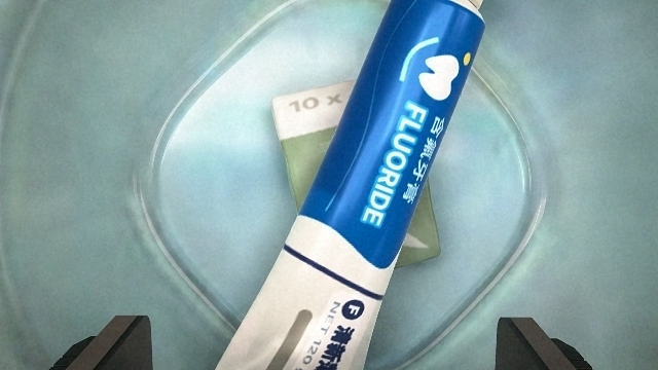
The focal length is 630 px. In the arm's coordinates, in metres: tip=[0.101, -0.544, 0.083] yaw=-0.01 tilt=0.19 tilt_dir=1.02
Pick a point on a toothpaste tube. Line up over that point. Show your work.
Toothpaste tube: pixel (365, 227)
Where the gripper would land: (308, 300)
Offset right in the image ~ 0.019 m
Offset up in the image ~ 0.025 m
Image right, in the arm's axes = (cos(yaw), sin(yaw)) = (cos(-0.01), sin(-0.01)) = (1.000, -0.010)
Image up, in the arm's axes = (-sin(yaw), cos(yaw)) = (0.010, 1.000)
Move = offset right * image right + offset up * image up = 0.019 * (1.000, -0.010) + 0.025 * (0.010, 1.000) = (0.019, 0.025) m
New position = tip + move = (0.101, -0.544) + (0.019, 0.025) = (0.120, -0.519) m
Length of the move = sqrt(0.019**2 + 0.025**2) = 0.031 m
Lined up before the move (within 0.02 m)? 0.031 >= 0.02, so no
